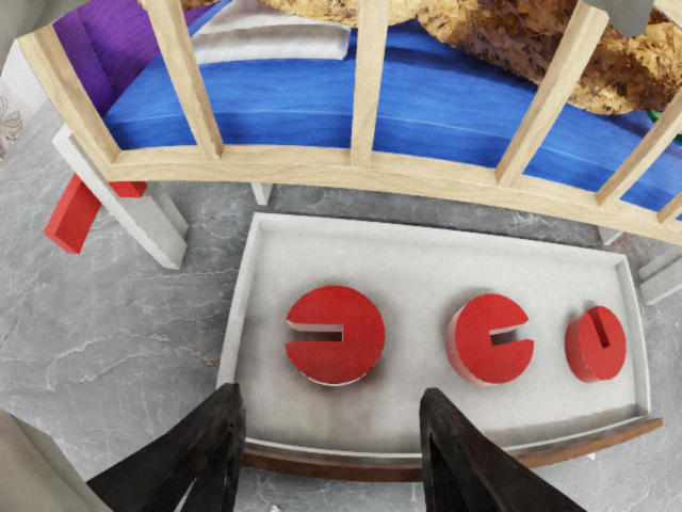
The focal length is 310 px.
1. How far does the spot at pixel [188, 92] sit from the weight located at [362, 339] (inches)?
about 4.4 inches
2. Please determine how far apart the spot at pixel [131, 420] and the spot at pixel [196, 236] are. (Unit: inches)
about 4.8 inches
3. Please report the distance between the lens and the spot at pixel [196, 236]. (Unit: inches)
about 7.3 inches
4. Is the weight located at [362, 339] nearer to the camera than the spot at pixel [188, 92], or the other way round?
the spot at pixel [188, 92]
